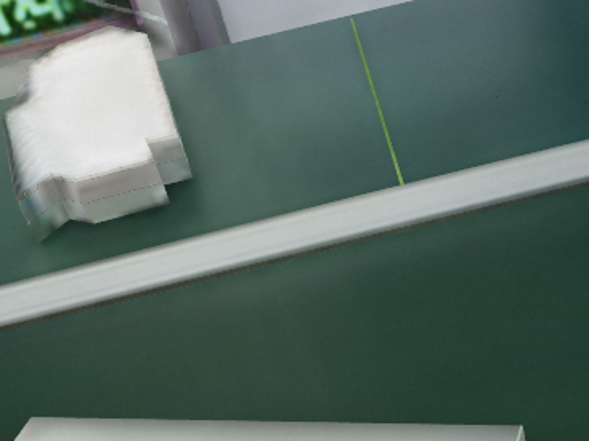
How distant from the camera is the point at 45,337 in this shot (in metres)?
0.696

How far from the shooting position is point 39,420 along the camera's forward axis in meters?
0.564

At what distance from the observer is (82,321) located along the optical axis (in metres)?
0.700

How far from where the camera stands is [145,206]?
788mm

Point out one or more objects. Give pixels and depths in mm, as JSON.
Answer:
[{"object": "white notched block", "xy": [100, 97], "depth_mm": 874}]

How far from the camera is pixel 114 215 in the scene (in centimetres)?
79.0

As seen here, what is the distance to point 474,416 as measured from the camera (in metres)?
0.542

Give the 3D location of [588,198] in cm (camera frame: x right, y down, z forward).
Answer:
(17.1, -1.4, 67.4)

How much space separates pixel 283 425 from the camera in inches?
20.24

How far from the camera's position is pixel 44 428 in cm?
55.8
